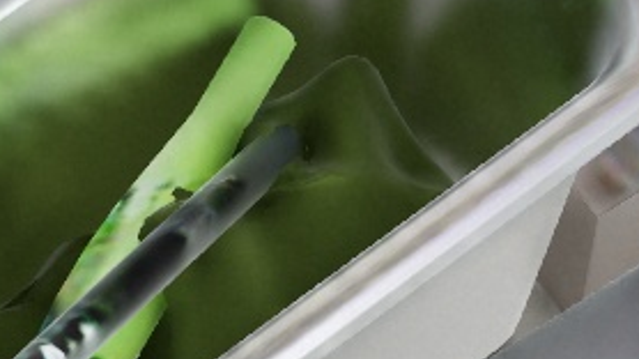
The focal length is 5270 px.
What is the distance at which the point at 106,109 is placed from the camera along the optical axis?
1116 millimetres

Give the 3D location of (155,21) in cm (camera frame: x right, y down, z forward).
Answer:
(-3.4, -3.3, 110.1)

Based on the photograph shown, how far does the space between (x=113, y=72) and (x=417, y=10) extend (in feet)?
0.265

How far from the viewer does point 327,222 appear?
43.61 inches

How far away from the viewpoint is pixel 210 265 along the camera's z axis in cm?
108.8

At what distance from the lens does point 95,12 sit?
1079 millimetres

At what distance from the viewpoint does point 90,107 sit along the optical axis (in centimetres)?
111.0

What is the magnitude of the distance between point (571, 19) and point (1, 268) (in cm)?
13.9

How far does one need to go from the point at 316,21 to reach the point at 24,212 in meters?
0.081

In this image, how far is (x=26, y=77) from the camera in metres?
1.079

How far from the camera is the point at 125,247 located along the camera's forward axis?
1.102 metres

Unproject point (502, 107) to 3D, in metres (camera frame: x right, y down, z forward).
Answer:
(0.040, -0.016, 1.145)

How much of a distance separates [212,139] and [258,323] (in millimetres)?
41

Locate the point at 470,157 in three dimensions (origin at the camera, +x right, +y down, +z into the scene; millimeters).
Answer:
(33, -5, 1173)

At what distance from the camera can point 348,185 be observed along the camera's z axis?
1.107 m

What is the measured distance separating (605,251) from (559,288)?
30 millimetres

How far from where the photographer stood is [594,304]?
3.573ft
